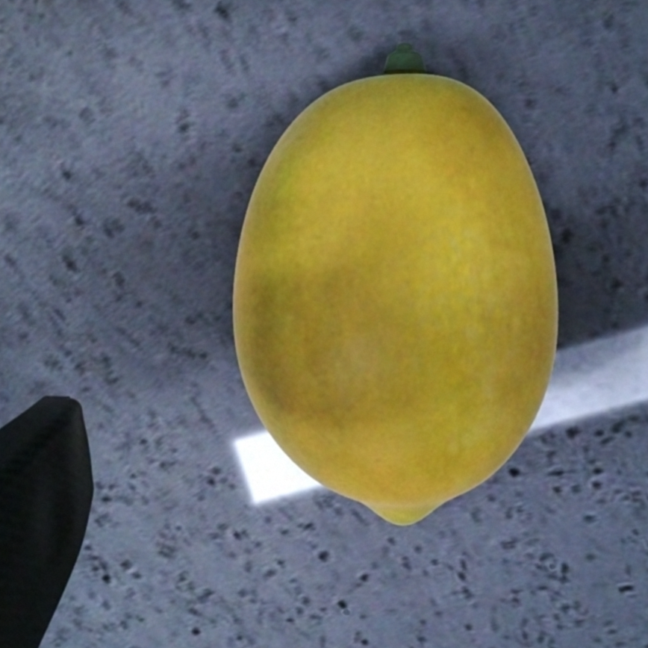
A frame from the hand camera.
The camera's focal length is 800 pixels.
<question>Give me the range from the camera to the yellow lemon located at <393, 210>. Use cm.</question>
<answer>13.2 centimeters</answer>
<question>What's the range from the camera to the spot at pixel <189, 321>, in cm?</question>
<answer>20.1 centimeters</answer>
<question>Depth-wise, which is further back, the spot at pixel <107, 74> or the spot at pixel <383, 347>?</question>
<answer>The spot at pixel <107, 74></answer>
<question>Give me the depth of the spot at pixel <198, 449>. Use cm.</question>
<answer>20.6 centimeters</answer>
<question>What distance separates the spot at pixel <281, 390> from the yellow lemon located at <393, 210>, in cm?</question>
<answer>3.7 centimeters</answer>
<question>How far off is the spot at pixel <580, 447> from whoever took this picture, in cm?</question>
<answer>19.1 centimeters</answer>
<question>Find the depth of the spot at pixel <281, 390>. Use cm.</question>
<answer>14.1 centimeters</answer>
